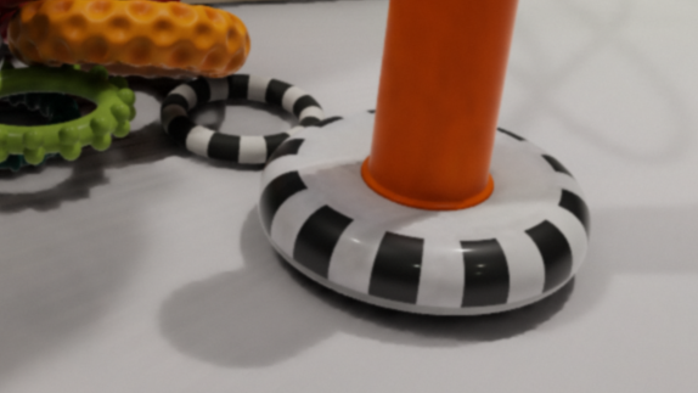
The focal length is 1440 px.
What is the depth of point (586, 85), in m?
0.585
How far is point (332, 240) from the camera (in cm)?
42.4
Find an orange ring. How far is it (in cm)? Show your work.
Position in the image: (196, 28)
Edges: (7, 30), (250, 44)
Apparent size = sqrt((250 - 7)^2 + (44 - 30)^2) = 243 px
Physical size ≈ 8.6 cm
Depth = focal length * physical size / apparent size = 1440 * 8.6 / 243 = 51.0 cm
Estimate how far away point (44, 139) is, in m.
0.467
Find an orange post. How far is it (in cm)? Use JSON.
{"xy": [355, 219], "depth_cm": 42.7}
